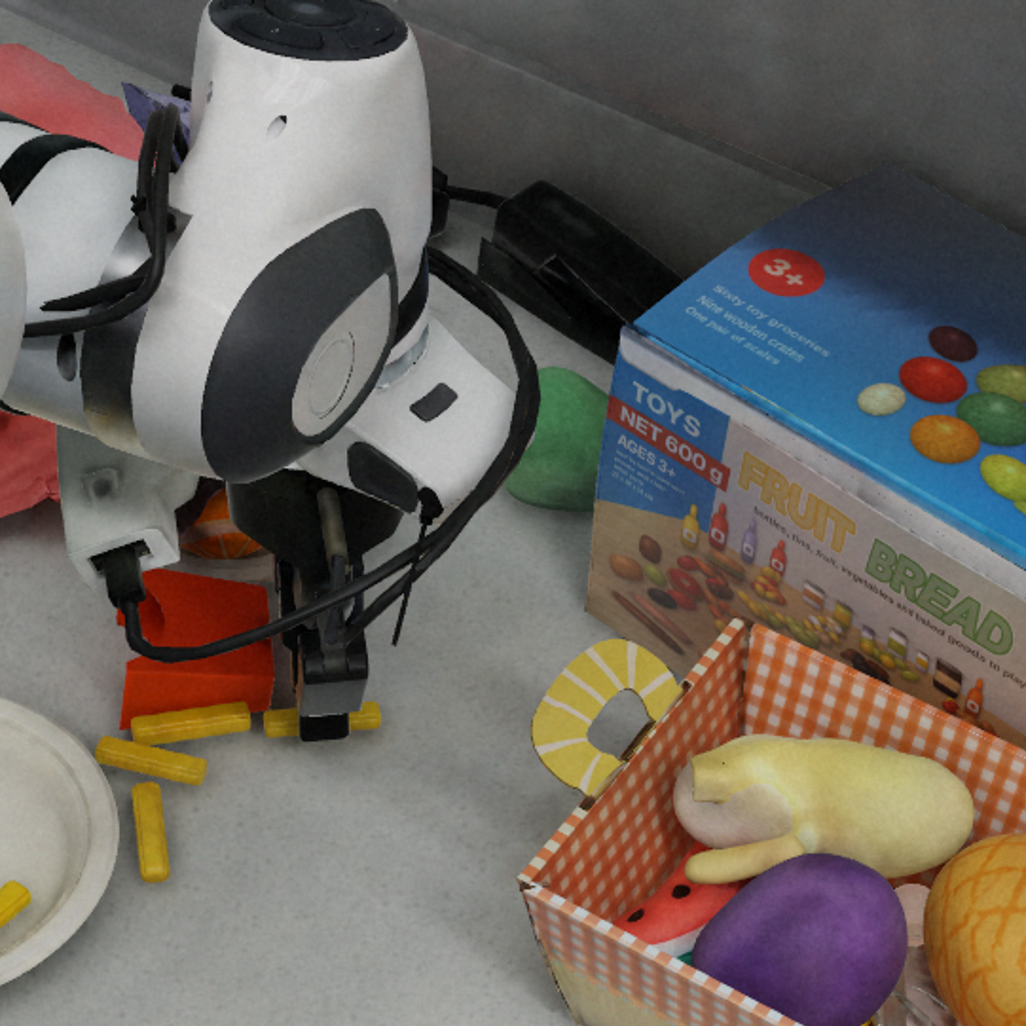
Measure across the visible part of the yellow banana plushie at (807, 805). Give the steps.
Actual size ~ 12.2 cm
Edge pixels: (675, 810), (972, 801)
Size in the image = sqrt((972 - 675)**2 + (810 - 801)**2) = 297 px
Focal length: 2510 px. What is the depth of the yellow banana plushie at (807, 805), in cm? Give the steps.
Distance = focal length * actual size / size in the image = 2510 * 12.2 / 297 = 103.1 cm
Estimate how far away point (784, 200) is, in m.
1.29
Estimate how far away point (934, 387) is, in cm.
106.7
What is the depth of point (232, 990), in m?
1.04
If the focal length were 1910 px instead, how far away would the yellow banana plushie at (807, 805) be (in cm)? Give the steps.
Distance = focal length * actual size / size in the image = 1910 * 12.2 / 297 = 78.5 cm
